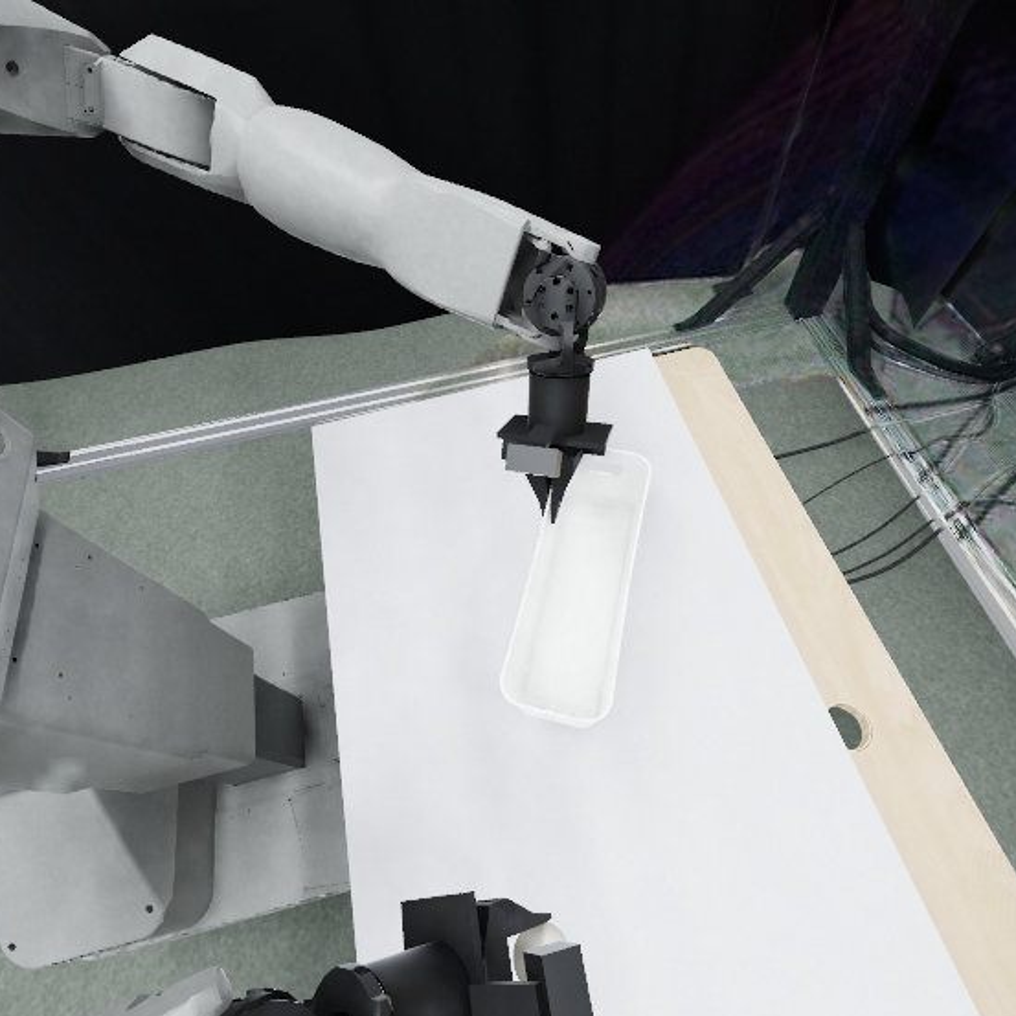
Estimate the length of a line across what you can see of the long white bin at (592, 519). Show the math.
Physical size: about 9.8 cm
Edge pixels: (529, 576), (628, 593)
Apparent size = sqrt((628 - 529)^2 + (593 - 576)^2) = 100 px
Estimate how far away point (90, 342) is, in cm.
170.0
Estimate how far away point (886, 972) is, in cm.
48.0
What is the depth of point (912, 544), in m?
1.31
